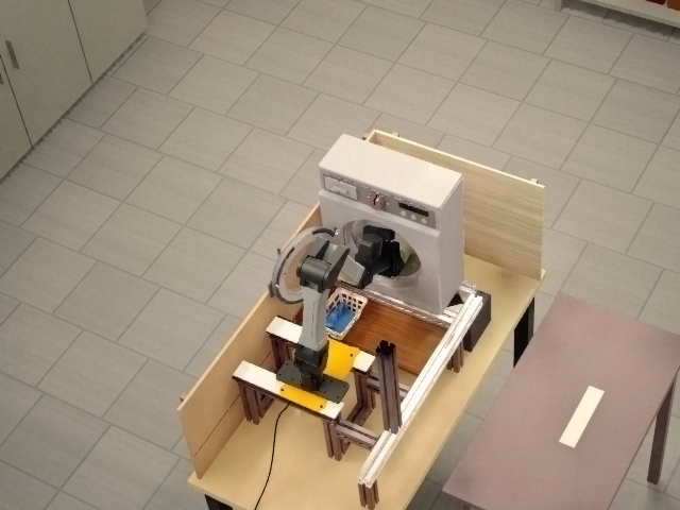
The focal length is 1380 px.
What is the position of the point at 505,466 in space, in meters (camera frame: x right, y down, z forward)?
(0.457, 0.587, 3.831)

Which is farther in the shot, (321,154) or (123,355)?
(321,154)

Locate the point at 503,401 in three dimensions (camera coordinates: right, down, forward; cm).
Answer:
(46.8, 42.0, 397.6)

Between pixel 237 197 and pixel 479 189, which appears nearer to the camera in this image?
pixel 479 189

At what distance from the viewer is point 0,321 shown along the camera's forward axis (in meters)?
5.302

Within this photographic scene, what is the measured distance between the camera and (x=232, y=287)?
5317 mm

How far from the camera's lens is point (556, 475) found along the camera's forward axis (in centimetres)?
380.0

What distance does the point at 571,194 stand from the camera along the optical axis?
548.6cm

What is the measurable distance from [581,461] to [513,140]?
7.086ft

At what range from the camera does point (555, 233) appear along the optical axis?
17.588 ft

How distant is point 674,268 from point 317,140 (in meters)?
1.575

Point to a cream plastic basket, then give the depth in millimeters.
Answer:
(334, 295), 4047 millimeters

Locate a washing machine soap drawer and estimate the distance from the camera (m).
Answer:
(342,187), 3.808 m

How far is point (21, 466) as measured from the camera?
15.923ft

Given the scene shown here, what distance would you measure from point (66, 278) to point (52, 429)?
711 millimetres

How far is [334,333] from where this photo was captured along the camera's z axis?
395.2 centimetres

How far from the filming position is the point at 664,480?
460.2 centimetres

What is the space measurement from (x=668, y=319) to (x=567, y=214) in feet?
2.056

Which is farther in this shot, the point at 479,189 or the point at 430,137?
the point at 430,137
